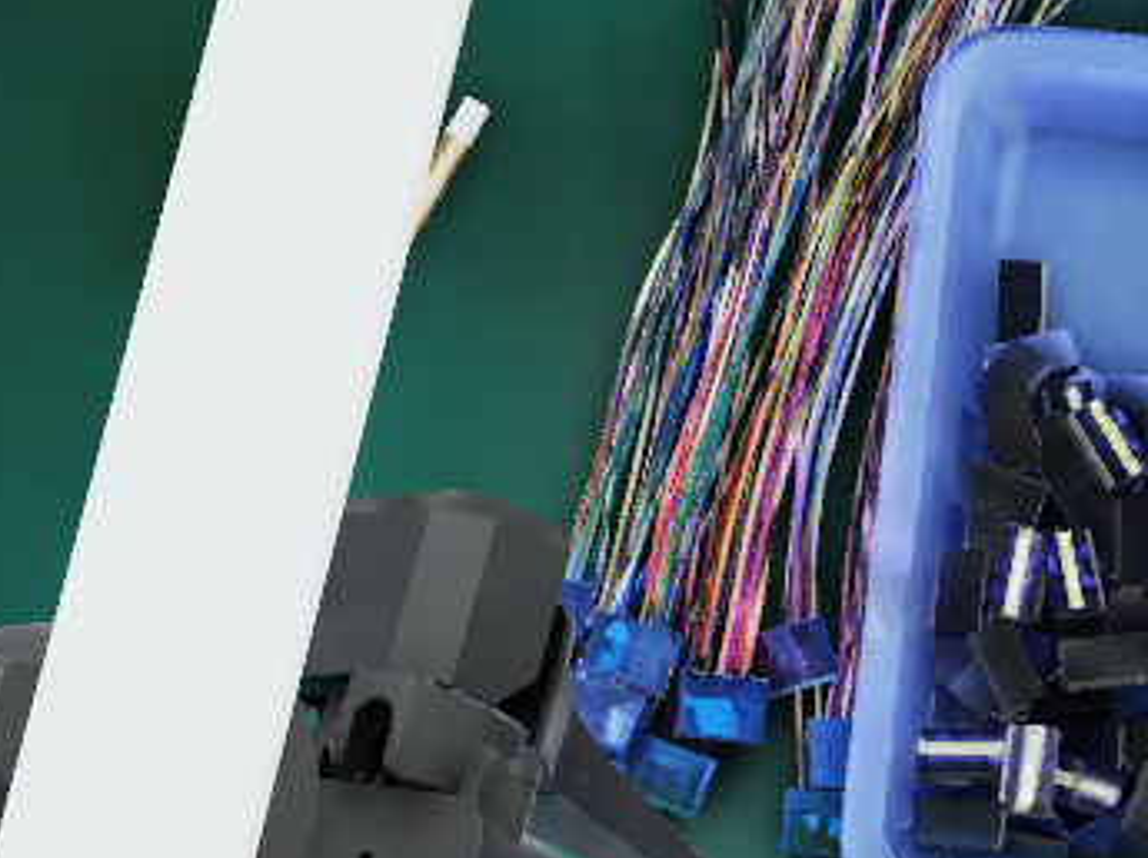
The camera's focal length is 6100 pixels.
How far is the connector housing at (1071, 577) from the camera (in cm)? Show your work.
Actual size ≈ 2.3 cm
Edge pixels: (1062, 528), (1080, 617)
Size in the image = √((1080 − 1062)² + (617 − 528)²) = 91 px
Depth = focal length × actual size ÷ size in the image = 6100 × 2.3 ÷ 91 = 154.2 cm
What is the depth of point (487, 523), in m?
1.150
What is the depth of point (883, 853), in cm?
147.1
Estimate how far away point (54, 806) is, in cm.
80.9
